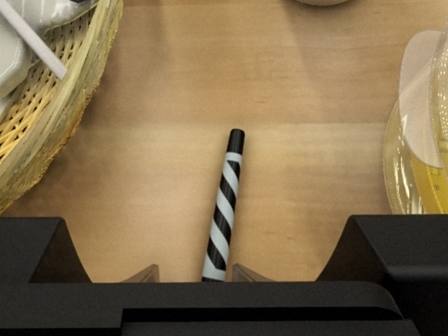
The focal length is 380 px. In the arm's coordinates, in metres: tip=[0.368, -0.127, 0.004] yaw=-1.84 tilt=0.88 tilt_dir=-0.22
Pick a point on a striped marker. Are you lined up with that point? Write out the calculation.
Striped marker: at (215, 245)
Spot straight below the gripper: (197, 272)
Gap right in the image ≈ 0.008 m
Gap up in the image ≈ 0.012 m
Image right, in the arm's axes = (cos(yaw), sin(yaw)) = (cos(-1.84), sin(-1.84)) = (-0.266, -0.964)
Image up, in the arm's axes = (-sin(yaw), cos(yaw)) = (0.964, -0.266)
Move = gap right × image right + gap up × image up = 0.008 × (-0.266, -0.964) + 0.012 × (0.964, -0.266) = (0.009, -0.011) m
Target = tip + move = (0.368, -0.127) + (0.009, -0.011) = (0.377, -0.138) m
Distance to move = √(0.009² + (-0.011)²) = 0.014 m
Lined up (within 0.02 m)? 0.014 < 0.02, so yes
